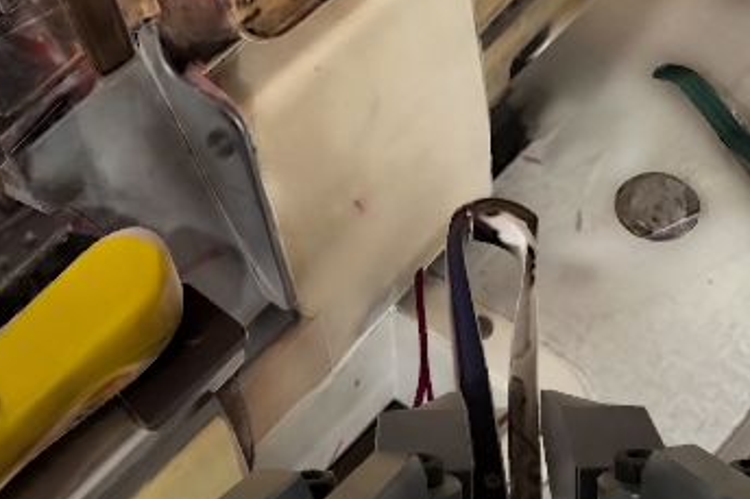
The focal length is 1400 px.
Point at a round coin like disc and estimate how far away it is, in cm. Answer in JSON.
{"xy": [646, 197], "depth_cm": 36.6}
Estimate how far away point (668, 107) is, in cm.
38.9
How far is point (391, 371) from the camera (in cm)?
37.0
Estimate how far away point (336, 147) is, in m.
0.29
